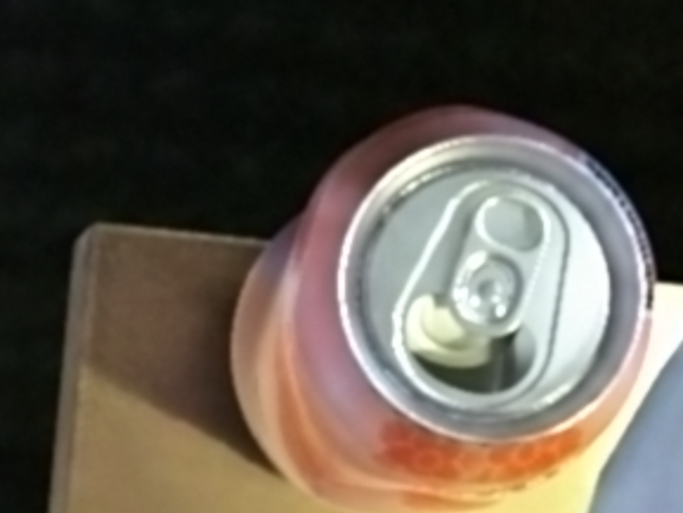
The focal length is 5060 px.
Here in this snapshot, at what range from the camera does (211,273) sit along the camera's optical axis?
0.988 m

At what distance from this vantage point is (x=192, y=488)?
3.227 feet

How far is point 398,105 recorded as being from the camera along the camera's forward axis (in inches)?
70.43

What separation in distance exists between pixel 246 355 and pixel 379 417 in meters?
0.091

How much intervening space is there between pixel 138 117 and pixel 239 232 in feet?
0.177

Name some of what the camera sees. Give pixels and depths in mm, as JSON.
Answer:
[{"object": "pink drink can", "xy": [471, 277], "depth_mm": 876}]

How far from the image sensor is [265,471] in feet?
3.236

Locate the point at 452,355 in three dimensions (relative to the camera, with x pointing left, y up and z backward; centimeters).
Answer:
(-1.9, -1.7, -88.3)

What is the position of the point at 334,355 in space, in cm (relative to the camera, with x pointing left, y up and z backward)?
(0.1, -1.7, -87.7)

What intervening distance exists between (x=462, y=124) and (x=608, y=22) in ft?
3.017

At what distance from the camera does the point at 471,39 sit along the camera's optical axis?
179.5 cm

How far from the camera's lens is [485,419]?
2.876 feet

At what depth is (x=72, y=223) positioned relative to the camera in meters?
1.767

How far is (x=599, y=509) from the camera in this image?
54.7 centimetres

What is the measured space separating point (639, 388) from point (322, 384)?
0.134m
